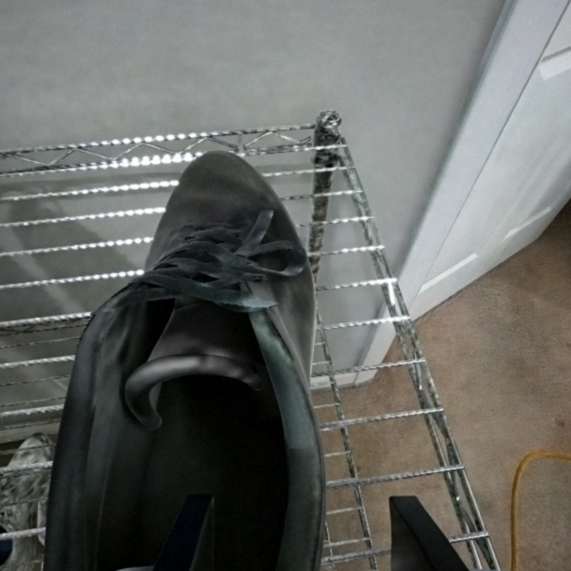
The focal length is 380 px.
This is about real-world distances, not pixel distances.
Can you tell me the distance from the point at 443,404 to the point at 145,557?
42.71 inches

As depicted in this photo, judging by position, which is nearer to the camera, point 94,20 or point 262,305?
point 262,305

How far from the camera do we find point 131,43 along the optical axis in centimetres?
33.4

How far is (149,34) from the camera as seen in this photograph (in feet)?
1.088

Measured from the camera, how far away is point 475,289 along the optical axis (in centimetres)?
133.0

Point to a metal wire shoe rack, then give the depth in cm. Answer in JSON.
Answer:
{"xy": [325, 153], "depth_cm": 36.3}

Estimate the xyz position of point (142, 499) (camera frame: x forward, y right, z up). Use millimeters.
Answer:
(176, -67, -100)

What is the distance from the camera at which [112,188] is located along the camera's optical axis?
0.311m

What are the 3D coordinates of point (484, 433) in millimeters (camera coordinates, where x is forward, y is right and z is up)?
(1046, 549, -408)

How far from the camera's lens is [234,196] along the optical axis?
23.1cm

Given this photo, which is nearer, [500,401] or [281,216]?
[281,216]

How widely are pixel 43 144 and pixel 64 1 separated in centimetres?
14.3

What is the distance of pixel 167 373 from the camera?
0.146 metres

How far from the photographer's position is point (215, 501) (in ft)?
0.581

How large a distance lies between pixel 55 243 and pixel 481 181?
0.754 m

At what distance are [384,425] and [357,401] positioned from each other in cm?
9.4

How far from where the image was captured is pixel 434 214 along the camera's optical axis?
0.574 metres

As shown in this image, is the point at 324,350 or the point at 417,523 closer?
the point at 417,523
